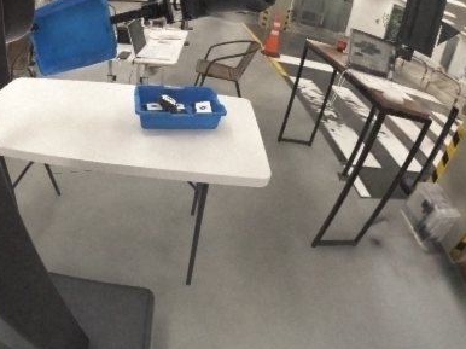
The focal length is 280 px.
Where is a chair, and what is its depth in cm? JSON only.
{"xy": [211, 70], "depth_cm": 259.6}
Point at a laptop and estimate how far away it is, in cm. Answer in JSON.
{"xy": [378, 51], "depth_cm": 128.4}
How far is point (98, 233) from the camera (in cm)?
146.6
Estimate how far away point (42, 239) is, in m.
1.356
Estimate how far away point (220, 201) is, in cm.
181.0
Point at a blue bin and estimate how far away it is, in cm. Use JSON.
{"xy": [207, 121], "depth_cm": 98.5}
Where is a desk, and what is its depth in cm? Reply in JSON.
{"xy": [388, 106], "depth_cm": 102.7}
